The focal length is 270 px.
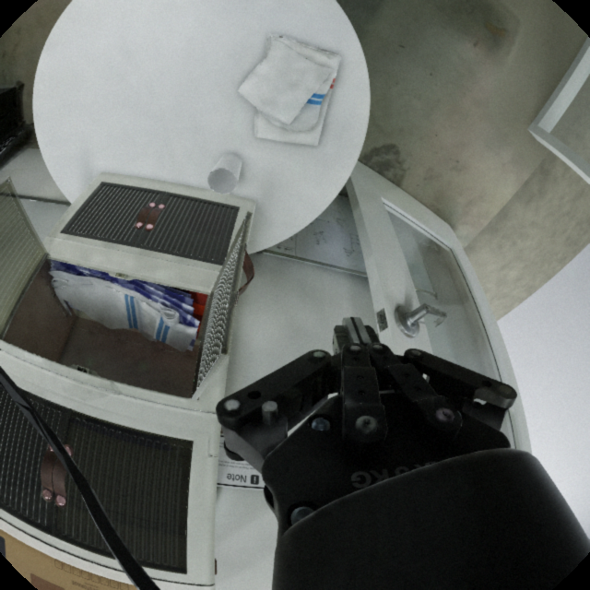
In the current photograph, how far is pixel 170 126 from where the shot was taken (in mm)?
493

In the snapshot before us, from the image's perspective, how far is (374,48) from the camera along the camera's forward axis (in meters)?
0.80

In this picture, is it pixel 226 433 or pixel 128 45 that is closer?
pixel 226 433

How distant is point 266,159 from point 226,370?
1.559ft

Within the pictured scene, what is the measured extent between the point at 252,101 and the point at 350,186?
2.189ft

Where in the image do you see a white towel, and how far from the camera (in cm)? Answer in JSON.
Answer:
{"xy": [293, 108], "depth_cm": 45.7}

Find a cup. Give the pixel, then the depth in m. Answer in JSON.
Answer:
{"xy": [223, 176], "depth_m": 0.579}

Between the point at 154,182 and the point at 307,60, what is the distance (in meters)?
0.47

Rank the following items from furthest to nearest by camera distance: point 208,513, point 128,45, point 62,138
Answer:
point 62,138 > point 128,45 > point 208,513

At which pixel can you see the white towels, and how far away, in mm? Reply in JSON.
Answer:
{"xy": [319, 54], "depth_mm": 368}

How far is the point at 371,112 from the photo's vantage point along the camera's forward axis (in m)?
1.06

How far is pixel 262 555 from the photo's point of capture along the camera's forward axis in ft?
1.46

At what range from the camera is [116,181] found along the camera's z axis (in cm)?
55.6

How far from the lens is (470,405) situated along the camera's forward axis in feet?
0.29

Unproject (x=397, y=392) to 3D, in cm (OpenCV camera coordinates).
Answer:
(3.8, 3.6, 9.0)

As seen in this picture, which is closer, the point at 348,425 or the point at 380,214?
the point at 348,425

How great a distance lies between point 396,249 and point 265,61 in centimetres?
70.5

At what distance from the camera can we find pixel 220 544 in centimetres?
43.6

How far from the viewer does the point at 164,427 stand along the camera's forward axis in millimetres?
315

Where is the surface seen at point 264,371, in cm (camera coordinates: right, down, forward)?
(-9.0, 22.4, 76.1)
